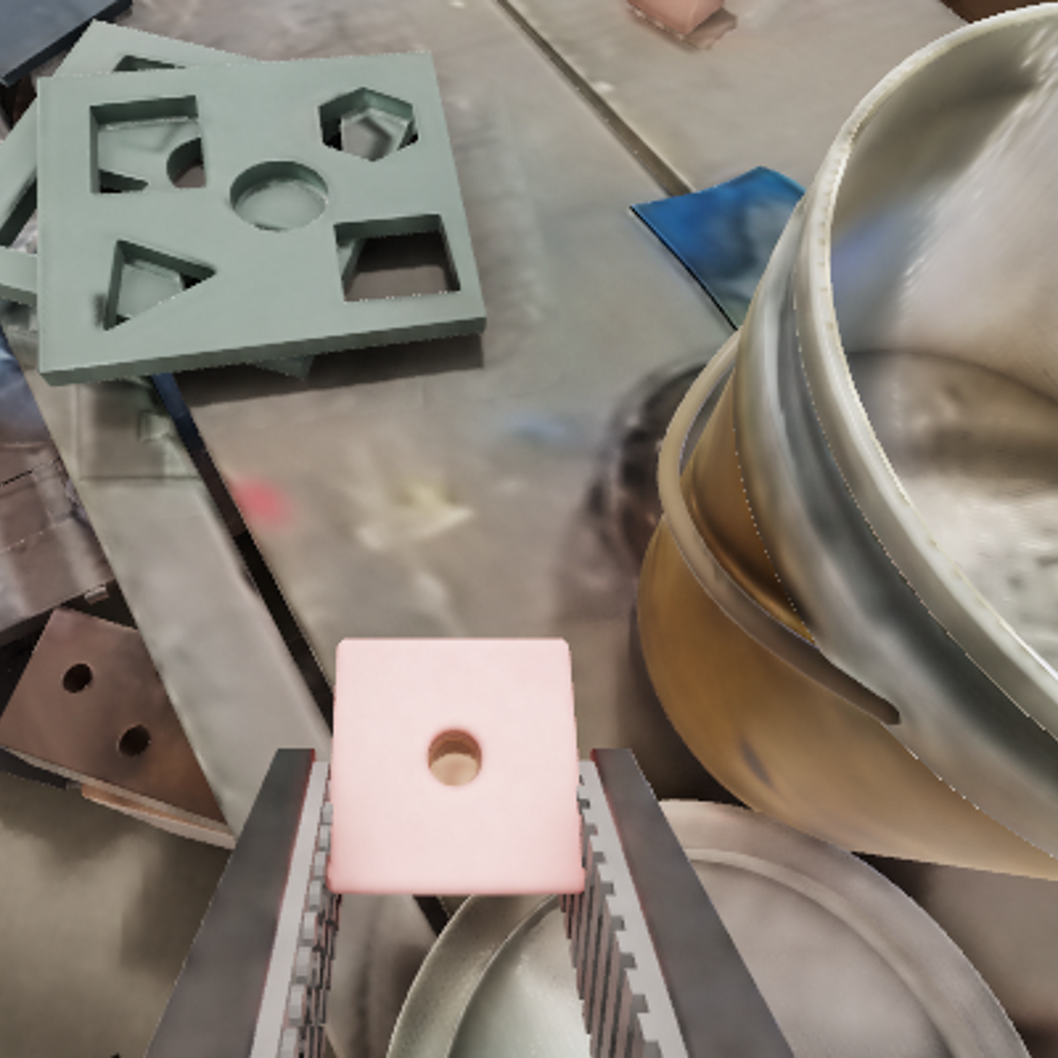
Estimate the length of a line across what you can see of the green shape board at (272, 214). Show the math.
Physical size ~ 12.3 cm
Endpoints: (37, 232), (462, 200)
Apparent size = sqrt((462 - 37)**2 + (232 - 200)**2) = 426 px
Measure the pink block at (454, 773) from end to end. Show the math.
Physical size ~ 2.9 cm
Endpoints: (454, 640), (454, 893)
Apparent size = 893 - 640 = 253 px
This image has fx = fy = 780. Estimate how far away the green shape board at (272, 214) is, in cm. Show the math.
Distance from the camera = focal length * physical size / apparent size = 780 * 12.3 / 426 = 22.5 cm
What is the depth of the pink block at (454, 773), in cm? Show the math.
Distance from the camera = focal length * physical size / apparent size = 780 * 2.9 / 253 = 8.9 cm
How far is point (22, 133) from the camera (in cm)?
24.8
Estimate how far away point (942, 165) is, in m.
0.132
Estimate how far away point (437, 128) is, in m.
0.252
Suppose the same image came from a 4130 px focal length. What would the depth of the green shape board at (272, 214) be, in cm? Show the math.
Distance from the camera = focal length * physical size / apparent size = 4130 * 12.3 / 426 = 119.2 cm
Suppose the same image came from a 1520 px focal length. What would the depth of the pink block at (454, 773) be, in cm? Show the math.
Distance from the camera = focal length * physical size / apparent size = 1520 * 2.9 / 253 = 17.4 cm
